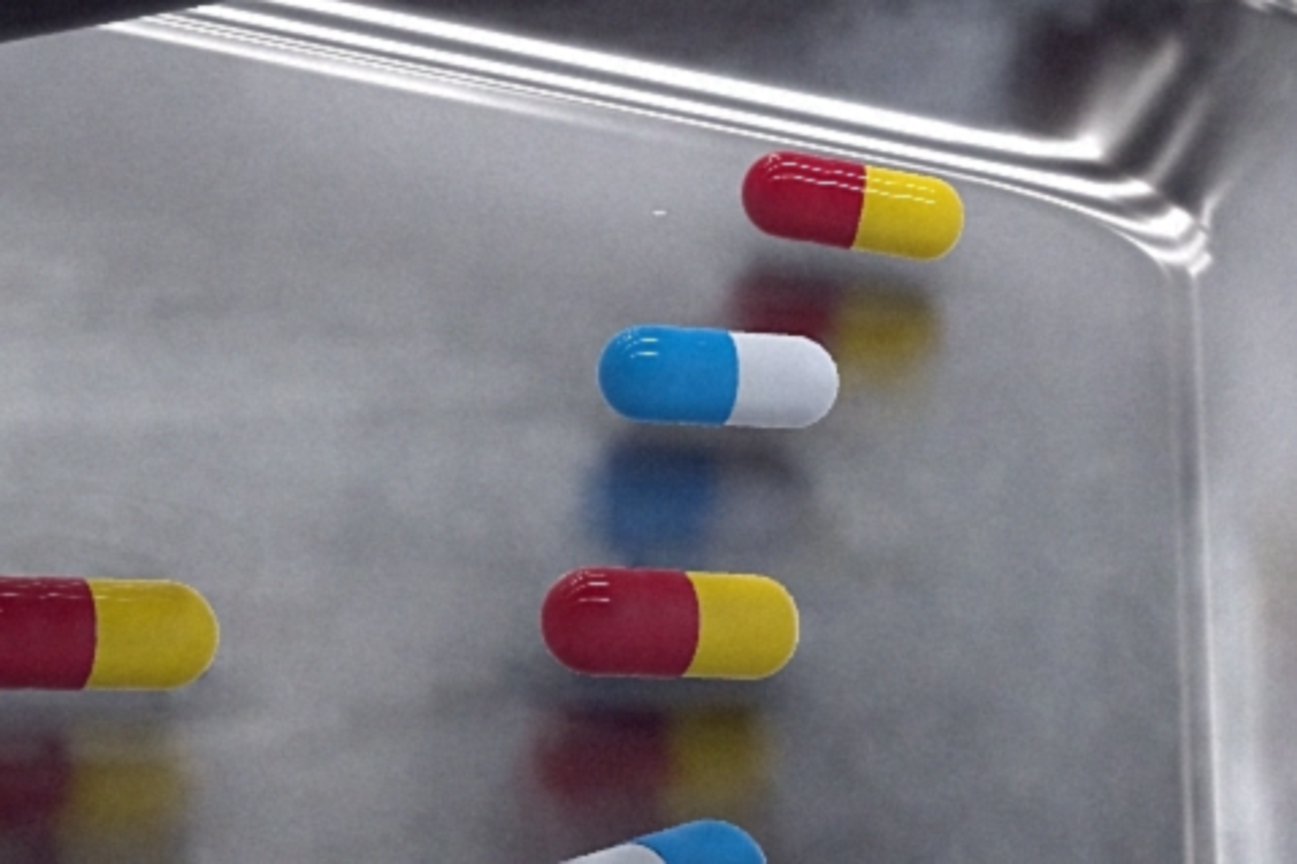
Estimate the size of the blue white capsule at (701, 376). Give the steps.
True size ≈ 2.0 cm
Edge pixels: (596, 370), (838, 384)
Apparent size = √((838 − 596)² + (384 − 370)²) = 242 px
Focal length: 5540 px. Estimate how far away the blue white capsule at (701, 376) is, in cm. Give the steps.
Depth = focal length × true size / apparent size = 5540 × 2.0 / 242 = 45.8 cm
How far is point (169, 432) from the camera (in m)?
0.416
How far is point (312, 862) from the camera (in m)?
0.353
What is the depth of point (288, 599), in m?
0.391
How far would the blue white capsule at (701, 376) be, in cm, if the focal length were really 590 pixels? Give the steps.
Depth = focal length × true size / apparent size = 590 × 2.0 / 242 = 4.9 cm
